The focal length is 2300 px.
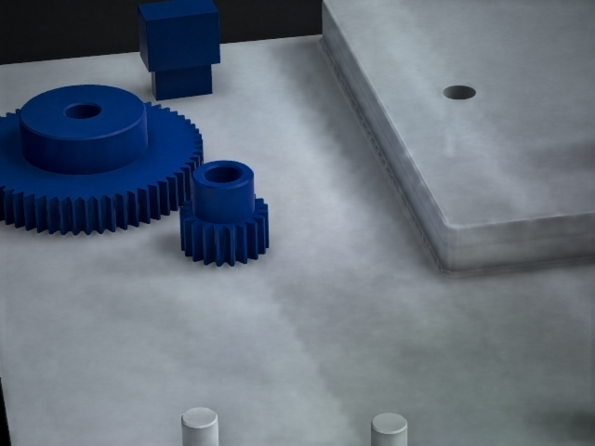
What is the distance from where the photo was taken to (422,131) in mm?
608

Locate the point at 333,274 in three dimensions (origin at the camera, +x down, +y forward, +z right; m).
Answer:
(0.013, 0.568, 0.009)

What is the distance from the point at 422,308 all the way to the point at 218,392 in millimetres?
60

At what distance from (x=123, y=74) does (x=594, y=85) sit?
5.52 inches

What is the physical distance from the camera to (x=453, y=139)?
1.978ft

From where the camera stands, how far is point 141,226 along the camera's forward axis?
59.2cm

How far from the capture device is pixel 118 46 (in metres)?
0.708

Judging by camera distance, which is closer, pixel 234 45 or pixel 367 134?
pixel 367 134

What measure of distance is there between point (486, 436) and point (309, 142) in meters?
0.151

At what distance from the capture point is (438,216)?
567 mm

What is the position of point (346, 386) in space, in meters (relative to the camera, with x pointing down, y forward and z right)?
(0.037, 0.523, 0.011)

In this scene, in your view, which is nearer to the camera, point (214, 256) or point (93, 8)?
point (214, 256)

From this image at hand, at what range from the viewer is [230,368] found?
53.1 cm

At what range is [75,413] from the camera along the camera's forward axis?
515 millimetres

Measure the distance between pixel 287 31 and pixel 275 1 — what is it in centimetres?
2.4

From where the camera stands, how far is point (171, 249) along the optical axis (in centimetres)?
58.1

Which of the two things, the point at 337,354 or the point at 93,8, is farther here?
the point at 93,8
